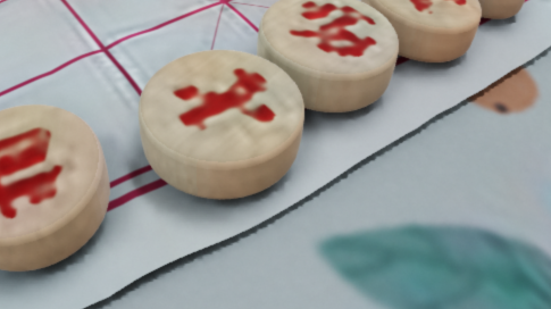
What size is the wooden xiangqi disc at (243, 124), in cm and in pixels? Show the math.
Real size ~ 2.3 cm
Edge pixels: (138, 124), (303, 124)
Size in the image = 303 - 138 = 165 px
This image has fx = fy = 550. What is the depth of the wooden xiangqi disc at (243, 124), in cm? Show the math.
Distance from the camera = focal length * real size / size in the image = 550 * 2.3 / 165 = 7.7 cm
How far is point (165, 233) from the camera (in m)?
0.077
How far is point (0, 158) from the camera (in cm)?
7.2
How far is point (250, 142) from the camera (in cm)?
7.5
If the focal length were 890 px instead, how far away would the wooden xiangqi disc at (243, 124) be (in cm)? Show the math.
Distance from the camera = focal length * real size / size in the image = 890 * 2.3 / 165 = 12.4 cm
